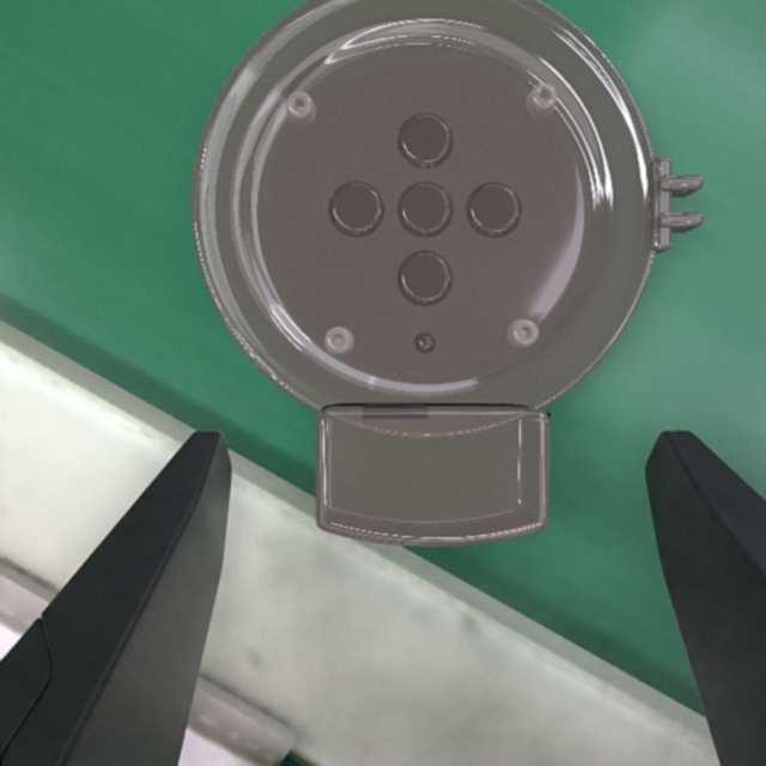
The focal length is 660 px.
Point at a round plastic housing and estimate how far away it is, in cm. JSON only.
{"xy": [459, 154], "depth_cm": 13.2}
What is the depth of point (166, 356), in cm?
13.6
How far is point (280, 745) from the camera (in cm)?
11.5
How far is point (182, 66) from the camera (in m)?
0.136
